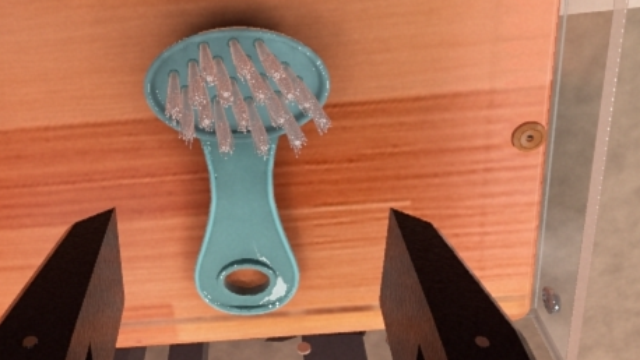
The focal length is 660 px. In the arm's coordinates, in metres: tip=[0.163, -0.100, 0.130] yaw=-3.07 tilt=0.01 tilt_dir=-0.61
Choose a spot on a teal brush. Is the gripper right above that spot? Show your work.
Teal brush: at (243, 88)
Where the gripper would land: (251, 175)
Gap right in the picture ≈ -0.002 m
Gap up in the picture ≈ 0.025 m
Picture right, in the arm's axes = (cos(yaw), sin(yaw)) = (cos(-3.07), sin(-3.07)) = (-0.997, -0.072)
Picture up, in the arm's axes = (-sin(yaw), cos(yaw)) = (0.072, -0.997)
Move = gap right × picture right + gap up × picture up = -0.002 × (-0.997, -0.072) + 0.025 × (0.072, -0.997) = (0.004, -0.025) m
Target = tip + move = (0.163, -0.100) + (0.004, -0.025) = (0.167, -0.125) m
Distance to move = √(0.004² + (-0.025)²) = 0.025 m
Lined up (within 0.02 m)? 0.025 ≥ 0.02, so no
